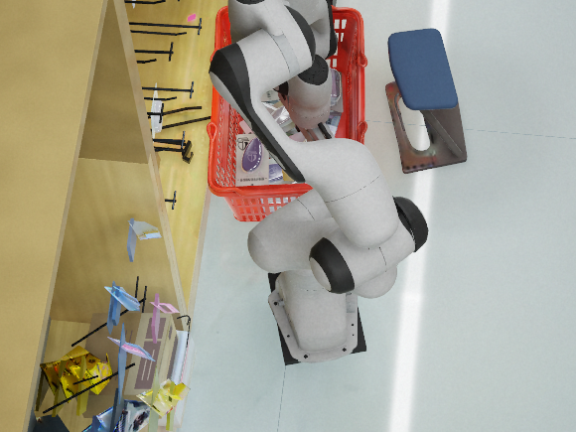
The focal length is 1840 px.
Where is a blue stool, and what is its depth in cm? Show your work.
Pixel: (418, 70)
Endpoints: (408, 30), (436, 167)
Size in the image = sqrt((436 - 408)**2 + (167 - 30)**2) = 140 px
Physical size ~ 31.1 cm
Depth = focal length * physical size / size in the image = 1840 * 31.1 / 140 = 408.7 cm
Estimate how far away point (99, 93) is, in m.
2.917
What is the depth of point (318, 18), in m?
3.723
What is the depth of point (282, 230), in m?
3.434
